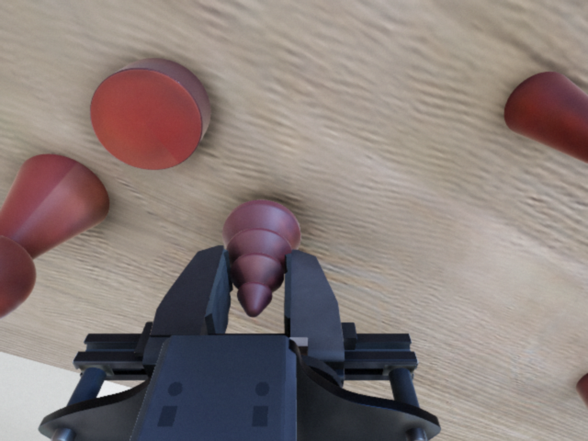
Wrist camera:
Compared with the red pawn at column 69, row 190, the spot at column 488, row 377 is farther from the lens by 9.7 cm.
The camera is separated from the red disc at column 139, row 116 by 13.1 cm.
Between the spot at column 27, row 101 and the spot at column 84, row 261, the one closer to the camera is the spot at column 27, row 101.
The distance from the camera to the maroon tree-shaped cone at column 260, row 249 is 14.0 cm.
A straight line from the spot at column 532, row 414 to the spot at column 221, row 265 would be 28.3 cm long.
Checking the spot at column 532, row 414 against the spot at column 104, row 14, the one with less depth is the spot at column 104, row 14.
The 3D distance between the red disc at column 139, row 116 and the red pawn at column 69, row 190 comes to 5.0 cm.
